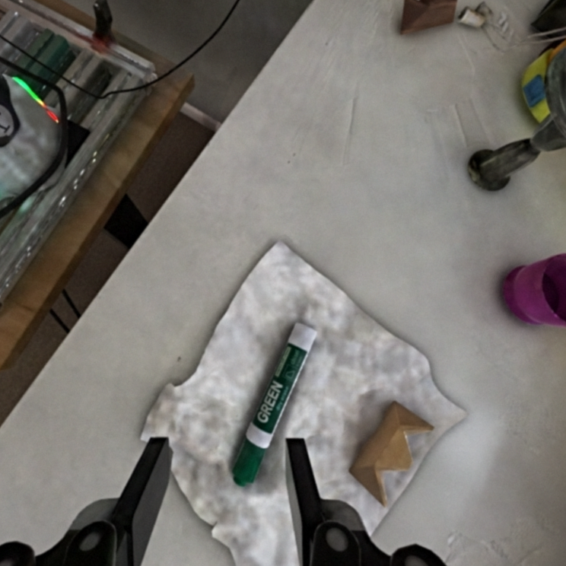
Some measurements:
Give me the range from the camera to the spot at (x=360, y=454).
22.1 cm
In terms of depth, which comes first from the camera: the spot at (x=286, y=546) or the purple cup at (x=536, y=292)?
the spot at (x=286, y=546)
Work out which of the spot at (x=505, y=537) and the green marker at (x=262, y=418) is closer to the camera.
the green marker at (x=262, y=418)
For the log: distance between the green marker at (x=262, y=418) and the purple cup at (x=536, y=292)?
23.0 cm
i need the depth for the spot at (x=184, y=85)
48.6 cm
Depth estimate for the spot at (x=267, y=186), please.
24.6 cm
